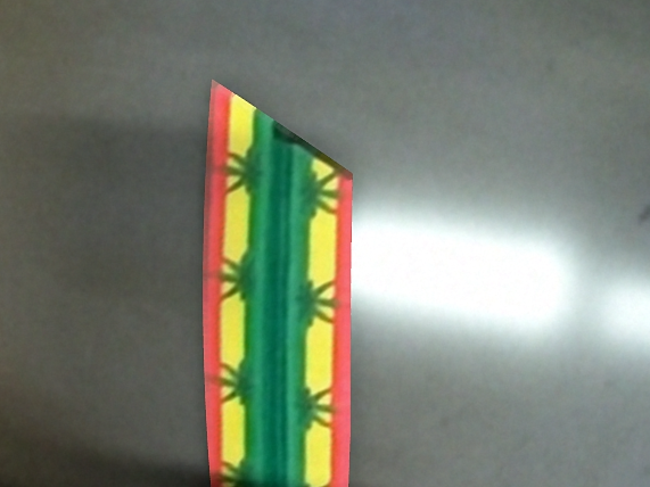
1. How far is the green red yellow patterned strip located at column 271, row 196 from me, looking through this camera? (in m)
Somewhere near 0.161 m.
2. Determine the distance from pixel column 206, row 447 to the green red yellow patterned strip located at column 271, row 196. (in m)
Just about 0.085 m.
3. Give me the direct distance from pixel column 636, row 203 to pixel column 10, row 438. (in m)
Around 0.245 m.
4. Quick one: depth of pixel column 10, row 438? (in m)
The depth is 0.172 m.
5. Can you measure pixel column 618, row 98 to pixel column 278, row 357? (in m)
Just about 0.141 m.
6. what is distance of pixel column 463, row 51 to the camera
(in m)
I'd estimate 0.159 m.
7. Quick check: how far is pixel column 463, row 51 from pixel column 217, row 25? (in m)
Around 0.082 m, point to point.
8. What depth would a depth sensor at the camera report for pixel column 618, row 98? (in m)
Depth: 0.153 m.
